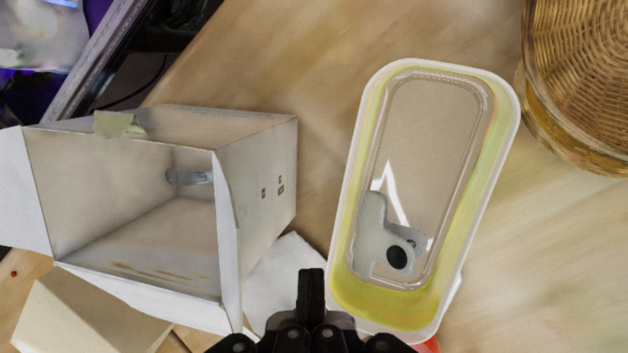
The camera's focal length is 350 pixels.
[request] What is the Euclidean distance between the wicker basket at (532, 46) and the spot at (213, 71)?
(A) 28.2 centimetres (B) 43.7 centimetres
[reply] A
[request] Say which is more distant from the camera: the wicker basket at (532, 46) or the spot at (558, 293).
(A) the wicker basket at (532, 46) (B) the spot at (558, 293)
[reply] B
[request] Compared with the spot at (457, 40), is the spot at (587, 24) closer to the camera?
(A) Yes (B) No
[reply] A
[request] Between the spot at (27, 60) and the spot at (216, 332), which is at greater depth?
(A) the spot at (216, 332) (B) the spot at (27, 60)
[reply] B
